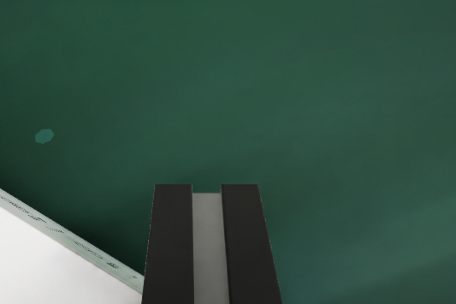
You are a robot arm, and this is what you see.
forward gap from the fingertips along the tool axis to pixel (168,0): 100 mm
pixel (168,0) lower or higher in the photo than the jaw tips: Higher
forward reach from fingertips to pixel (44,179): 61 mm
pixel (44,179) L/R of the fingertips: Left
